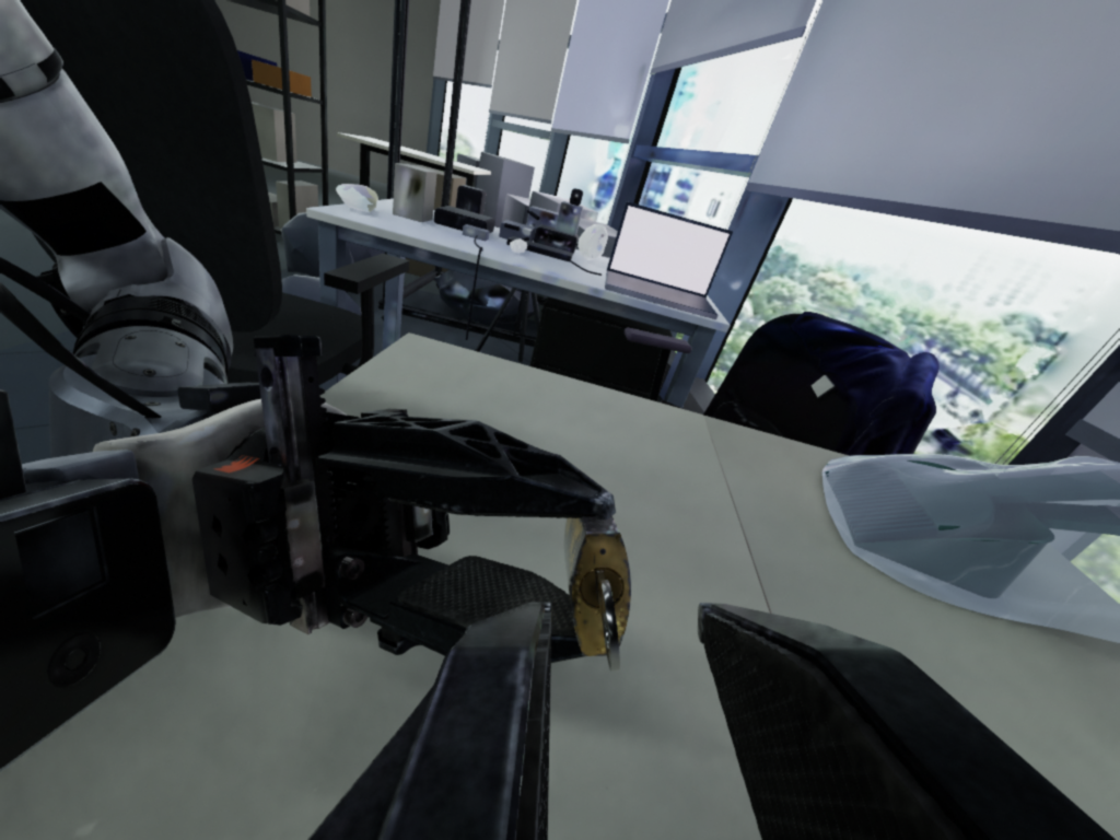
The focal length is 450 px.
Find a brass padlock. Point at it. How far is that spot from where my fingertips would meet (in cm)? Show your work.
Where the fingertips would meet: pixel (624, 618), depth ≈ 6.7 cm
Brass padlock: pixel (591, 556), depth ≈ 8.1 cm
Forward = object depth - fingertip depth = 8.1 - 6.7 = 1.4 cm
Right of the fingertips ≈ -0.4 cm
Down from the fingertips ≈ -0.5 cm
Total distance = √(forward² + right² + down²) = √(1.4² + (-0.4)² + (-0.5)²) = 1.5 cm
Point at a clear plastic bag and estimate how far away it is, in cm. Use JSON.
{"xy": [1066, 496], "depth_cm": 36.9}
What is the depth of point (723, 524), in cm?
39.3
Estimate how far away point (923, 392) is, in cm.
93.4
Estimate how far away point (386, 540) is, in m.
0.140
